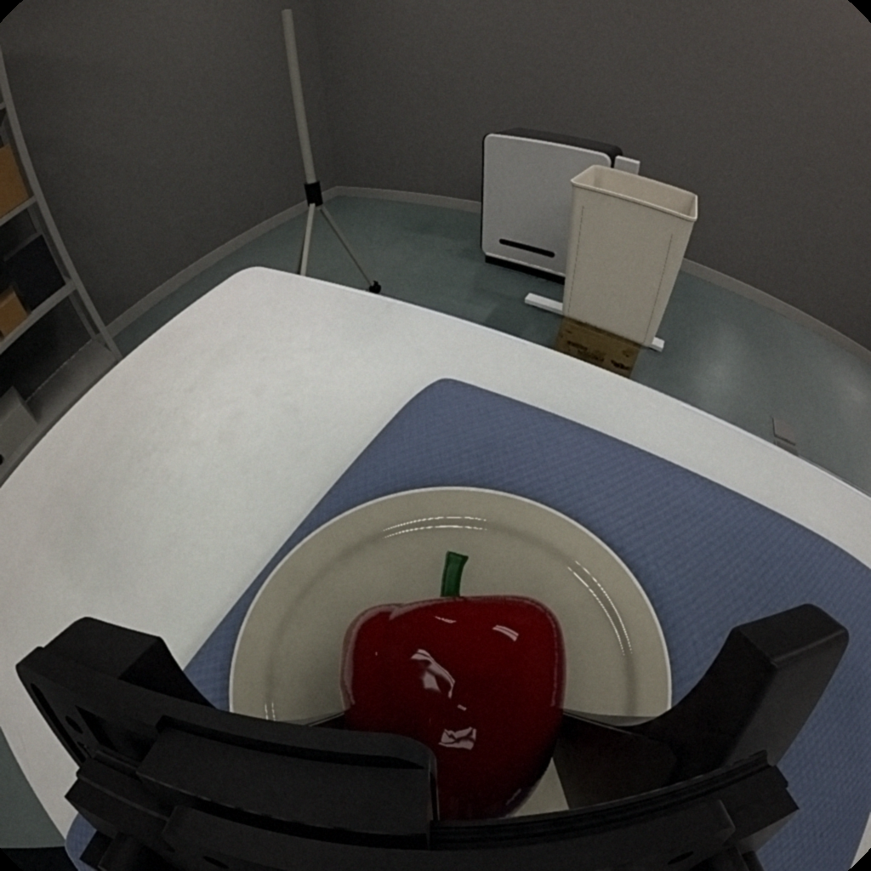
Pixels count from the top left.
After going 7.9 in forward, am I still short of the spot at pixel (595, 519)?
No.
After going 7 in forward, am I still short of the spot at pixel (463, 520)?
No.
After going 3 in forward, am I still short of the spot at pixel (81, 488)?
Yes.
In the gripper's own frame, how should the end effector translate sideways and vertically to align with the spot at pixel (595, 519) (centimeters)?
Right: 8.1 cm / up: 4.4 cm.
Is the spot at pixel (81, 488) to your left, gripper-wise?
Yes.
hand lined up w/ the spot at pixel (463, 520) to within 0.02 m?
No.
